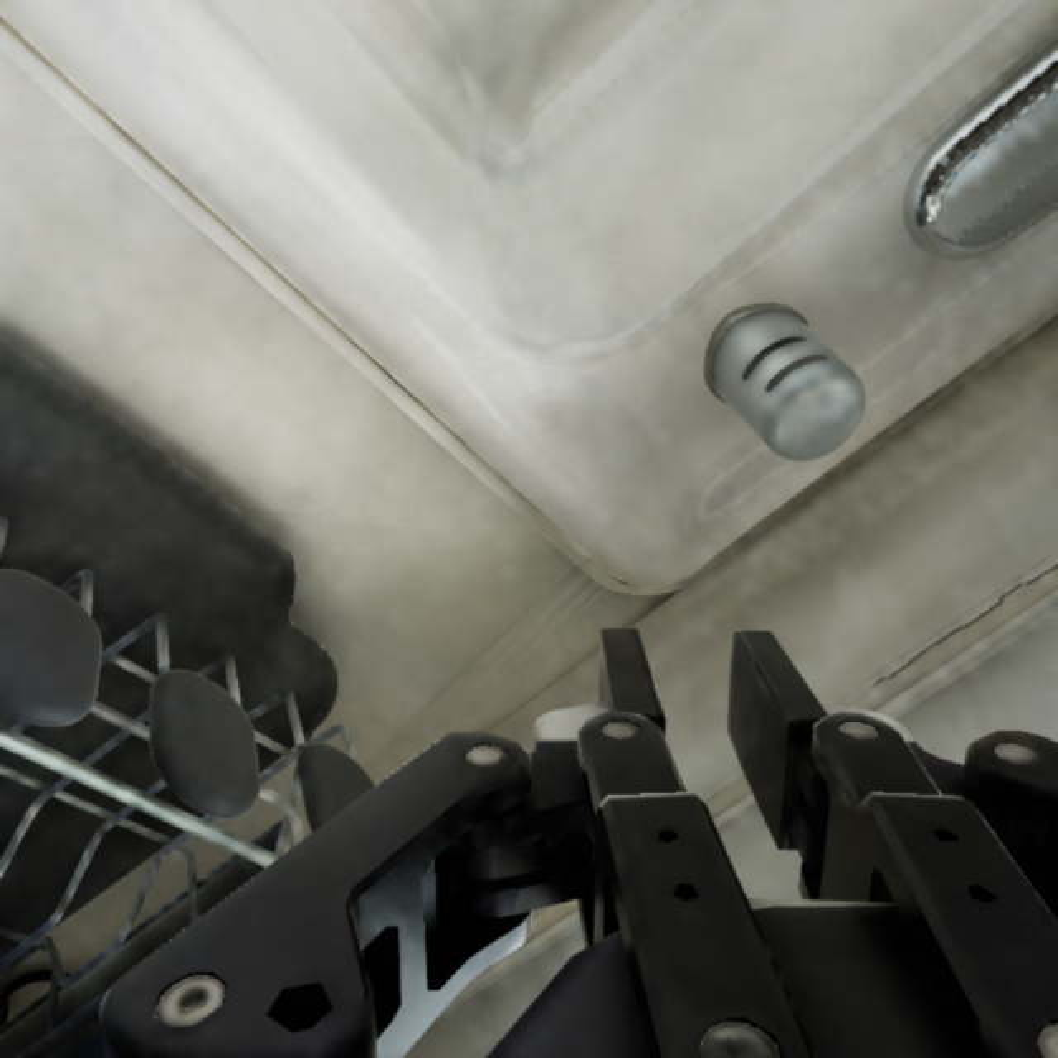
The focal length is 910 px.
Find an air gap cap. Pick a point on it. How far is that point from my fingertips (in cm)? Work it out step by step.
Where the fingertips would meet: at (682, 680), depth: about 17.0 cm
Air gap cap: at (817, 399), depth: about 32.6 cm
Forward = object depth - fingertip depth = 32.6 - 17.0 = 15.6 cm
Right of the fingertips: about 7.4 cm
Down from the fingertips: about -7.4 cm
Straight-line distance = sqrt(forward^2 + right^2 + down^2) = sqrt(15.6^2 + 7.4^2 + (-7.4)^2) = 18.8 cm
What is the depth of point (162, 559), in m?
0.351
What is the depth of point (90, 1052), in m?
0.394
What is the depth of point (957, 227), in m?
0.349
